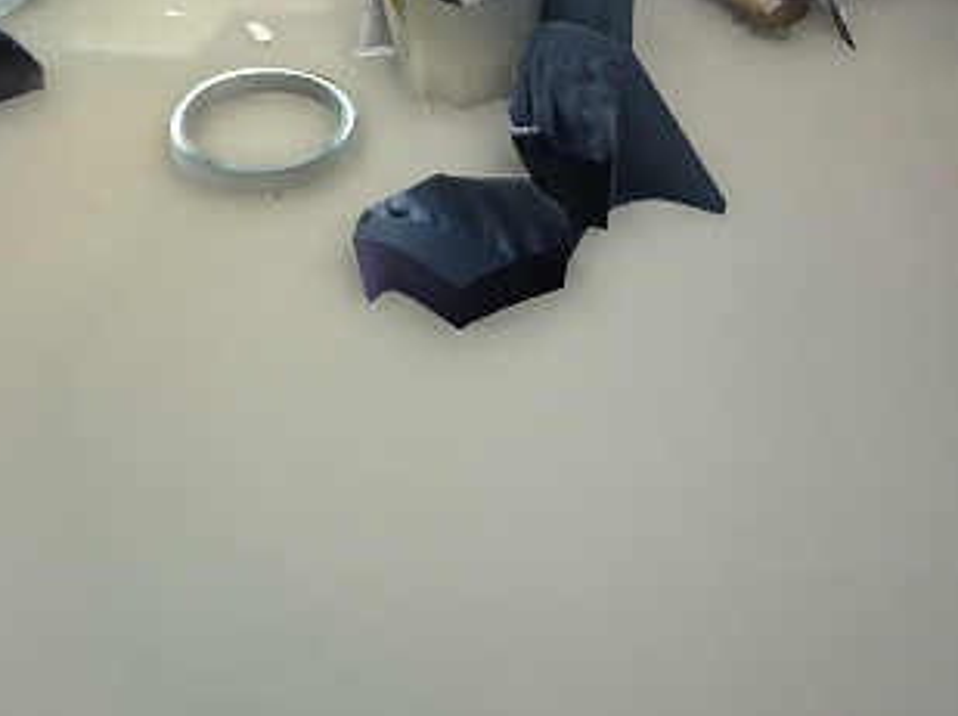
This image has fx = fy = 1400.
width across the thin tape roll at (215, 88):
86 mm.
